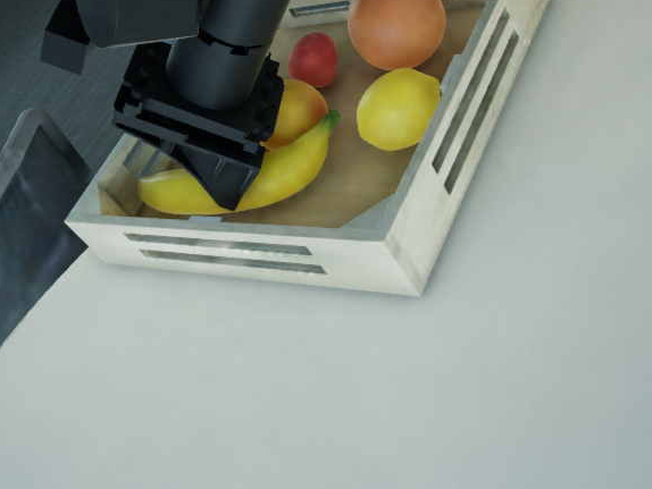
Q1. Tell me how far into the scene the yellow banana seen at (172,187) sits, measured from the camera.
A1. The estimated depth of the yellow banana seen at (172,187) from the camera is 0.671 meters.

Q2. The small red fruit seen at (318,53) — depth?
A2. The small red fruit seen at (318,53) has a depth from the camera of 0.702 meters.

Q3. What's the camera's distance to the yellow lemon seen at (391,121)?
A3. Looking through the camera, the yellow lemon seen at (391,121) is about 0.606 meters away.

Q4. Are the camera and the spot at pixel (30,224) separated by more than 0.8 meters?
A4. Yes.

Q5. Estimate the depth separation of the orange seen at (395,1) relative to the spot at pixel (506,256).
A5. The difference in camera distance, the orange seen at (395,1) minus the spot at pixel (506,256), is 0.103 meters.

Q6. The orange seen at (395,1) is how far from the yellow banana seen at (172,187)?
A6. Taking depth into account, the yellow banana seen at (172,187) and the orange seen at (395,1) are 0.214 meters apart.

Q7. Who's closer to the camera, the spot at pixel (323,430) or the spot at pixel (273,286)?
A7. In the depth comparison of the spot at pixel (323,430) and the spot at pixel (273,286), the closer one is the spot at pixel (323,430).

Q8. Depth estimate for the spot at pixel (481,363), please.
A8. In camera coordinates, the spot at pixel (481,363) has a depth of 0.502 meters.

